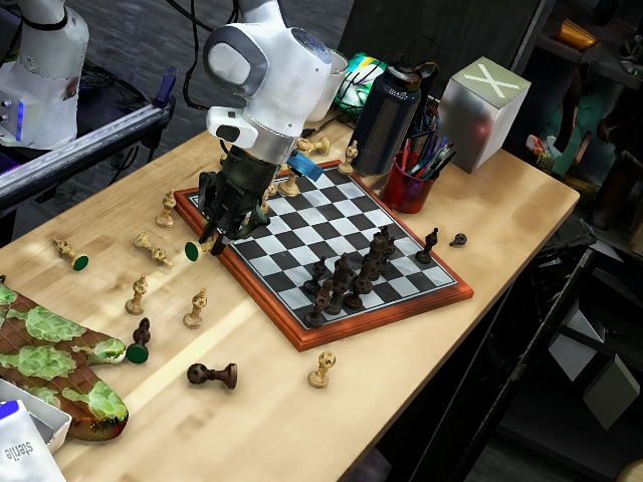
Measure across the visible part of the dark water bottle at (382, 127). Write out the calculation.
Physical size ≈ 8.8 cm
Edges: (358, 118), (403, 136)
Size in the image = sqrt((403 - 358)^2 + (136 - 118)^2) = 48 px
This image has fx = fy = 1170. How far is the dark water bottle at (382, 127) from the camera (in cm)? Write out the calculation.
Distance = focal length * physical size / size in the image = 1170 * 8.8 / 48 = 214.5 cm
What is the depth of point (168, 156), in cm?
200.5
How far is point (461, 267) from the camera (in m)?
2.007
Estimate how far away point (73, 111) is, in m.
2.097
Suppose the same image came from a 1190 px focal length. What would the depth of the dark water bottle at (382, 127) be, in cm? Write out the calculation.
Distance = focal length * physical size / size in the image = 1190 * 8.8 / 48 = 218.2 cm
